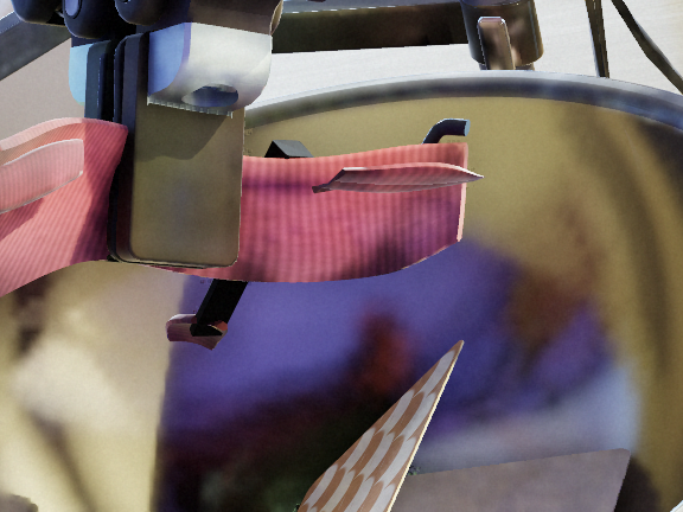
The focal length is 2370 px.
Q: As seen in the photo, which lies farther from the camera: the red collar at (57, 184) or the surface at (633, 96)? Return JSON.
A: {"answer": "surface at (633, 96)"}
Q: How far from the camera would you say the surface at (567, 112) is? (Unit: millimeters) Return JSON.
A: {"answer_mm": 441}
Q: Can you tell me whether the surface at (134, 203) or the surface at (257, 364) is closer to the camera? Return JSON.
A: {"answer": "surface at (134, 203)"}
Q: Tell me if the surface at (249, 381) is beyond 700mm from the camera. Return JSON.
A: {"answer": false}
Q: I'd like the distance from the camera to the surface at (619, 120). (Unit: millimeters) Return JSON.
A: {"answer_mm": 432}
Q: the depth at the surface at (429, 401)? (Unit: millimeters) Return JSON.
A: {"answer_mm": 421}
